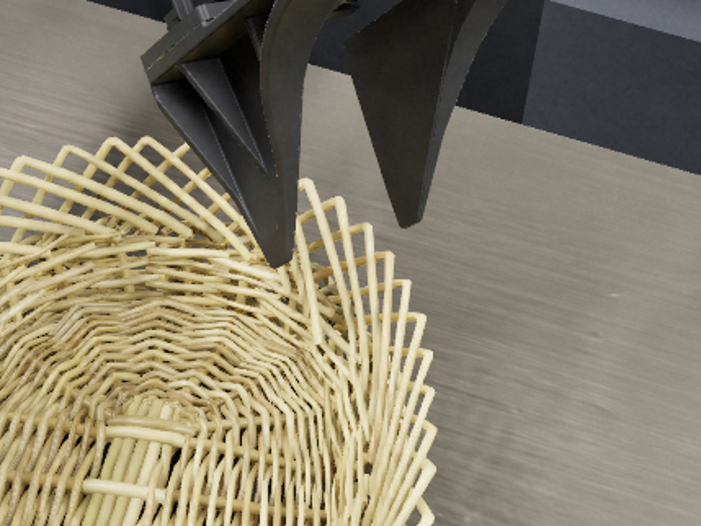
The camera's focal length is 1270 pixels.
The tan wicker basket at pixel (x=200, y=340) lies at a distance from pixel (x=371, y=82) of about 126 millimetres.
The tan wicker basket at pixel (x=200, y=340) sits 524 millimetres from the camera.
Relative to the camera, pixel (x=272, y=299) sits at a depth of 523 millimetres.
Looking at pixel (x=438, y=15) and pixel (x=523, y=389), the one further back is pixel (x=523, y=389).
